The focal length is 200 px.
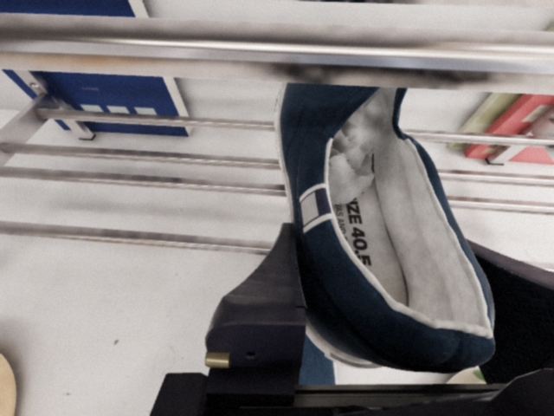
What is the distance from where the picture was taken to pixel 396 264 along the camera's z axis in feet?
0.39

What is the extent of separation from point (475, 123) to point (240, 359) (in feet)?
1.32

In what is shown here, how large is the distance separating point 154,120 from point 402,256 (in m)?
0.29

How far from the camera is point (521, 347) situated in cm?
6.7

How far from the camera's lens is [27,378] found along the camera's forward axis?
7.19 inches

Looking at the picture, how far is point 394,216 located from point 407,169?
0.092 ft

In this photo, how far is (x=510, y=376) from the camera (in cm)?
7.1

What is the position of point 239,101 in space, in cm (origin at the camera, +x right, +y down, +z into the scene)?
(-5.8, -16.4, 31.7)

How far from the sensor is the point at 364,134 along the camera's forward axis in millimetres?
132

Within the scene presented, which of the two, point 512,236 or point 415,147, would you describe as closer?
point 415,147

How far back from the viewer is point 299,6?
0.22 metres

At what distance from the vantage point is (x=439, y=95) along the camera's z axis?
0.28m

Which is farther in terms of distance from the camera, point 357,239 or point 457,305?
point 357,239

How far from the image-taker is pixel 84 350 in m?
0.19

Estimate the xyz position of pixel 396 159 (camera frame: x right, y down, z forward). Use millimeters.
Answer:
(76, -31, 130)

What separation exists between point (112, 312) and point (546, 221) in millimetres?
526

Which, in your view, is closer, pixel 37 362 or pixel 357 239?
pixel 357 239
